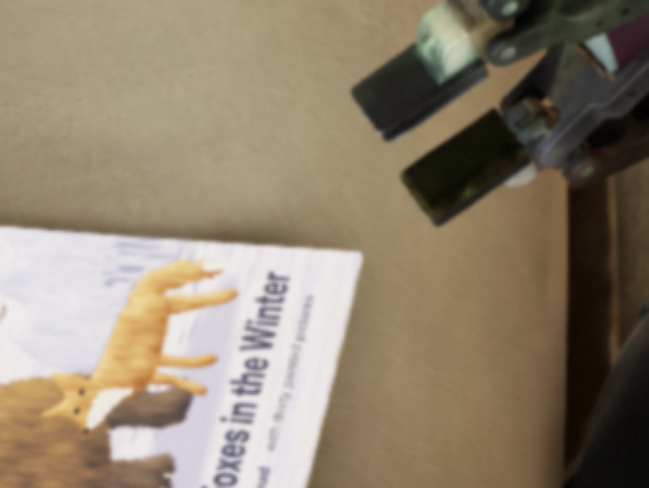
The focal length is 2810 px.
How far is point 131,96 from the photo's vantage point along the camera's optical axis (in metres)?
0.966

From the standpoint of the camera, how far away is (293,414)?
87.9 centimetres

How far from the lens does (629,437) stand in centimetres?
105.0

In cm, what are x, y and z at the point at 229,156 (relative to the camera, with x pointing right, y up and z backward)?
(-3.2, 2.9, -95.2)

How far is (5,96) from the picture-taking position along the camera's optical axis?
974mm

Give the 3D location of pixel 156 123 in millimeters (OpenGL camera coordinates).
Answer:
(-57, 41, -959)

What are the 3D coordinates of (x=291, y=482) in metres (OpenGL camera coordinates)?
(-0.010, -0.074, -0.865)

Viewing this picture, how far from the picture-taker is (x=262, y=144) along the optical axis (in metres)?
0.960

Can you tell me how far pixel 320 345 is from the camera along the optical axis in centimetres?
89.3

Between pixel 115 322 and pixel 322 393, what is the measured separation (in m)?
0.075

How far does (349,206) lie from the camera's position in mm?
967

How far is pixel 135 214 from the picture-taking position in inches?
37.00

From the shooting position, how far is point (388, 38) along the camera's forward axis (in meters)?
1.013
